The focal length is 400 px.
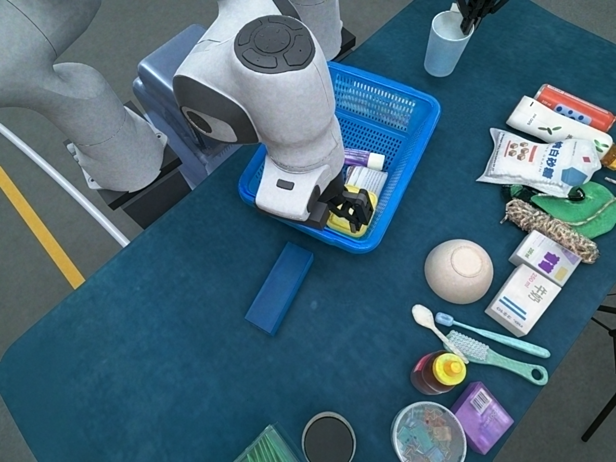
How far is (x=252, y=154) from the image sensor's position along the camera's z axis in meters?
0.853

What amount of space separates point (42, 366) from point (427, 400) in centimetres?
66.2

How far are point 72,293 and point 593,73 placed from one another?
3.894ft

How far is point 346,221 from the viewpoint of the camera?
0.701 metres

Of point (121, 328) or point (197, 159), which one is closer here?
point (121, 328)

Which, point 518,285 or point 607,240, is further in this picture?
point 607,240

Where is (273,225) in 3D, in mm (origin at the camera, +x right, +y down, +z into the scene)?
(-68, -11, 785)

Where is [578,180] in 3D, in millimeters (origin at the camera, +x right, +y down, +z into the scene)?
(502, -94, 741)

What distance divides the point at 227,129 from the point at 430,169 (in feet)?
1.728

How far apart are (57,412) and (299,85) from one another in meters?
0.677

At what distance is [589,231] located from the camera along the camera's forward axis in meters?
0.736

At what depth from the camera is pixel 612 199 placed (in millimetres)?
752

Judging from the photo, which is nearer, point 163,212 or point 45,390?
point 45,390

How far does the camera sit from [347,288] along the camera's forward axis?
28.67 inches

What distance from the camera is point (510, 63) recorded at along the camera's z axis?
3.009ft

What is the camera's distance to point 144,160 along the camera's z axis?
30.77 inches

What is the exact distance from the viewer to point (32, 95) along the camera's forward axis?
21.38 inches
